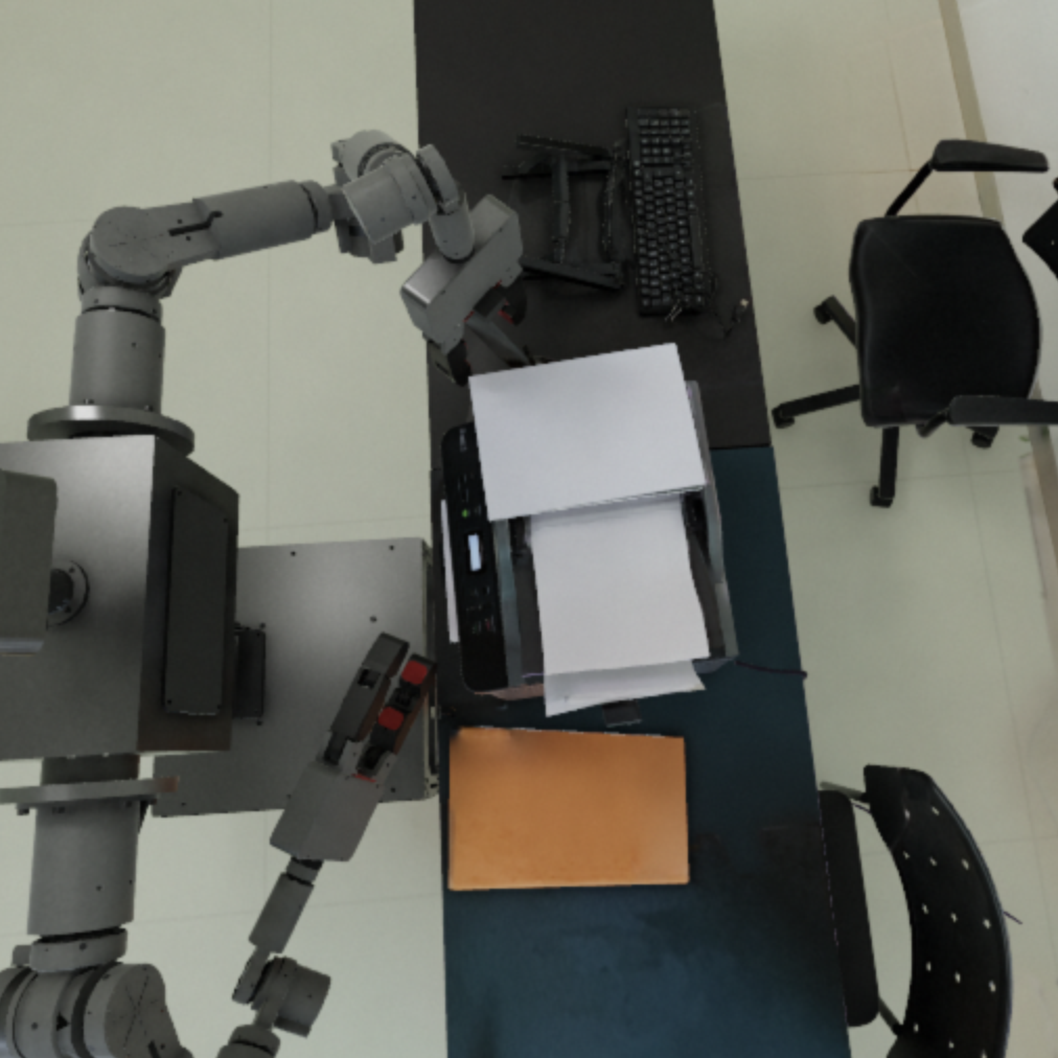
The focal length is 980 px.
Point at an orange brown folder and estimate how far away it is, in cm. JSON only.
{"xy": [544, 801], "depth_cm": 152.6}
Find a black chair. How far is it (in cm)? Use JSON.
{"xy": [985, 964], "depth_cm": 143.9}
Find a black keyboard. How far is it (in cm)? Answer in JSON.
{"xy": [684, 231], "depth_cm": 177.6}
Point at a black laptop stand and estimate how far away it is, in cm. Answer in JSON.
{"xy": [584, 277], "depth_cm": 170.8}
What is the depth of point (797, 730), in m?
1.578
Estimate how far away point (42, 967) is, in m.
0.926
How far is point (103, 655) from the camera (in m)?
0.948
